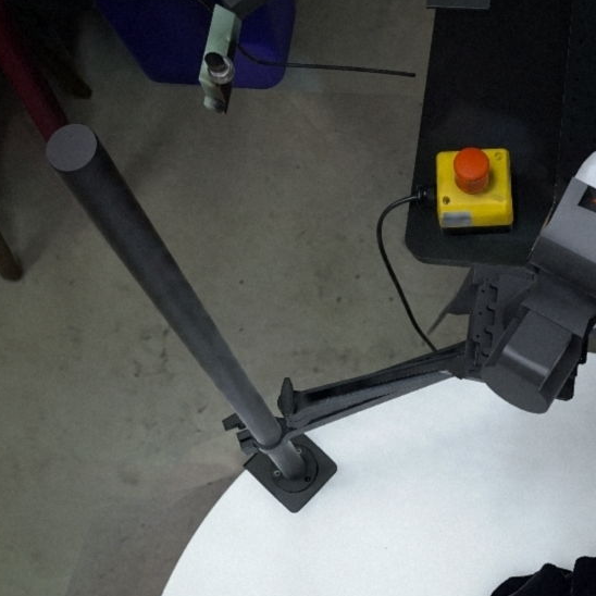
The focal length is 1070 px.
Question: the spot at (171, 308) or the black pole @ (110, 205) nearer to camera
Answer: the black pole @ (110, 205)

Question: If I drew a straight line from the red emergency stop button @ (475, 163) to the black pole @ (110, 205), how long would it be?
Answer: That's roughly 61.9 centimeters.

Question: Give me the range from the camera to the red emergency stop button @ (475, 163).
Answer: That's 109.6 centimeters.

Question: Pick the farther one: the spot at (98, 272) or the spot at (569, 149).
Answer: I think the spot at (98, 272).

